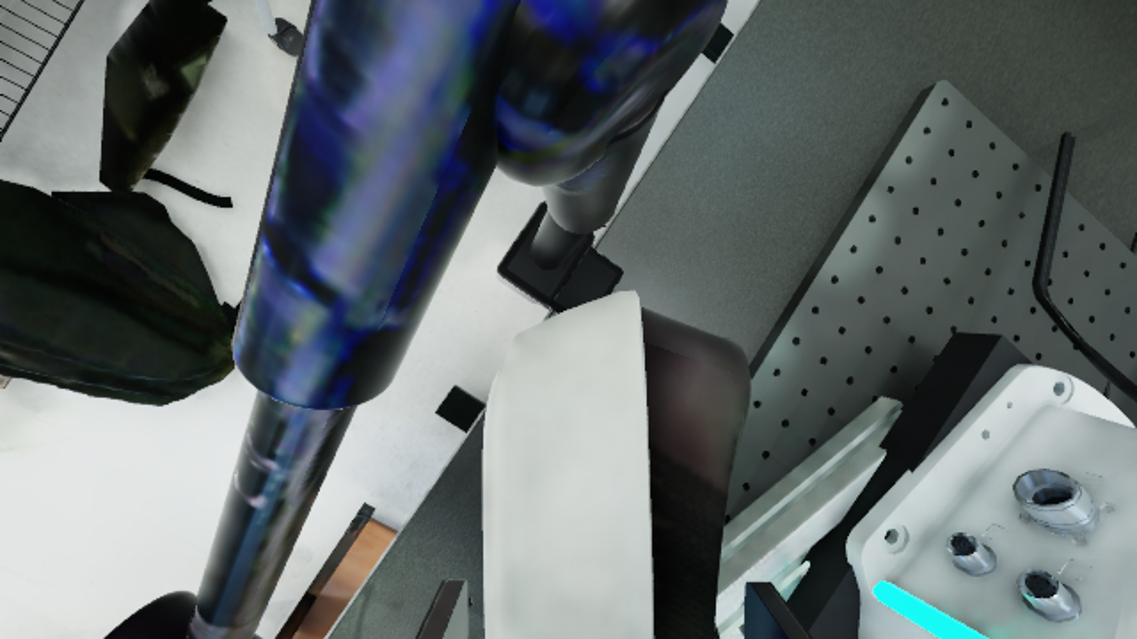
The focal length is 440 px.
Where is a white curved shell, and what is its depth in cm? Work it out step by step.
Pixel: (567, 400)
Endpoints: (483, 465), (735, 465)
Apparent size = 735 - 483 = 252 px
True size ~ 8.5 cm
Distance from the camera = focal length * true size / apparent size = 440 * 8.5 / 252 = 14.8 cm
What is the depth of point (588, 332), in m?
0.15
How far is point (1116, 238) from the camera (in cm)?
33.8
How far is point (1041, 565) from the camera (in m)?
0.20
